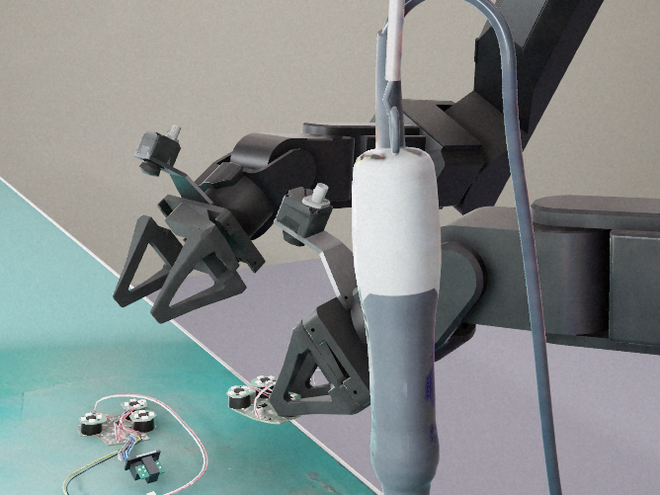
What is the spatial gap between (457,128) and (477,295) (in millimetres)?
565

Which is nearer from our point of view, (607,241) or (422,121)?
(607,241)

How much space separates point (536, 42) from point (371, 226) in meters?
0.679

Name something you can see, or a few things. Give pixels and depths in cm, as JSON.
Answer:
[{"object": "black electronic module", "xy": [143, 468], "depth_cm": 70.7}, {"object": "screwdriver cable", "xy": [500, 20], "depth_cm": 42.4}]

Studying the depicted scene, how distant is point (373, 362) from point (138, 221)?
1.710 ft

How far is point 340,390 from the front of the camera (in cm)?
66.7

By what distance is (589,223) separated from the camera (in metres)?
0.575

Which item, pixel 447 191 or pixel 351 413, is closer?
pixel 351 413

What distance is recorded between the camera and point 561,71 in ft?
3.670

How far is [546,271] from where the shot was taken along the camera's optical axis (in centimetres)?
58.5

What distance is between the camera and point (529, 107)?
113.0 centimetres

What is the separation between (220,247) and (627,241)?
409 millimetres

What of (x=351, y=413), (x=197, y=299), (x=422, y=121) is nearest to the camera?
(x=351, y=413)

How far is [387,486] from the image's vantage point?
48.5 centimetres

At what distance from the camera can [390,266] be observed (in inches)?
17.60

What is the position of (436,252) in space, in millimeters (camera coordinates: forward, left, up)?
(454, -45, -2)

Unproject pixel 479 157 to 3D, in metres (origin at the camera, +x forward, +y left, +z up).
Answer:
(1.137, -0.158, 0.095)

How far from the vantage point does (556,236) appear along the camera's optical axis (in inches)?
22.73
